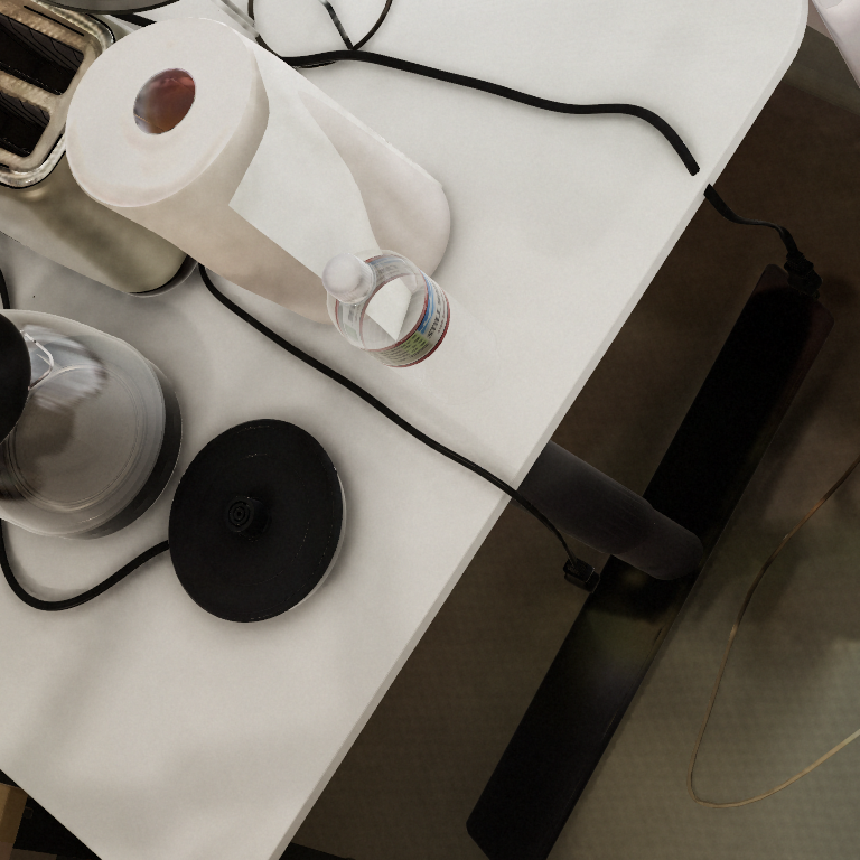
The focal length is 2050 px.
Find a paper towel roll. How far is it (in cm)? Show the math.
Location: (253, 130)
Endpoints: (203, 265), (312, 83)
Apparent size = sqrt((312 - 203)**2 + (265 - 83)**2) = 212 px
Physical size ~ 13.6 cm
Depth = focal length * physical size / apparent size = 2050 * 13.6 / 212 = 131.5 cm
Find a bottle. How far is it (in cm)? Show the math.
Location: (418, 324)
Endpoints: (389, 368), (443, 290)
Apparent size = sqrt((443 - 389)**2 + (368 - 290)**2) = 95 px
Physical size ~ 6.2 cm
Depth = focal length * physical size / apparent size = 2050 * 6.2 / 95 = 133.8 cm
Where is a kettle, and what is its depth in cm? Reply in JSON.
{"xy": [49, 400], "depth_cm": 138.1}
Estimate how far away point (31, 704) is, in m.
1.52
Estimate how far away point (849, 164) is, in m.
2.11
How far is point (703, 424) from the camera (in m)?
2.09
